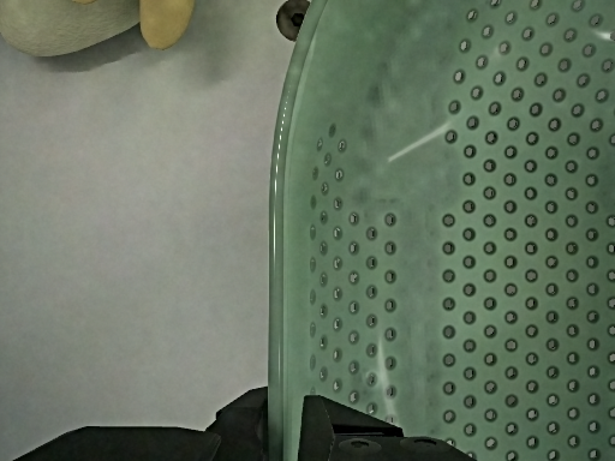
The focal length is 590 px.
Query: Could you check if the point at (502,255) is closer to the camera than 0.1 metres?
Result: No
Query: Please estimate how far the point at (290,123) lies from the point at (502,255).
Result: Roughly 0.122 metres
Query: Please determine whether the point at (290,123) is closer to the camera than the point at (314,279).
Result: Yes
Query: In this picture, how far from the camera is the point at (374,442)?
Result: Roughly 0.088 metres
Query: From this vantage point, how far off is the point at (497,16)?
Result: Roughly 0.181 metres
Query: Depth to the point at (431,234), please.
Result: Roughly 0.194 metres
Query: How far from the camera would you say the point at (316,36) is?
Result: Roughly 0.106 metres
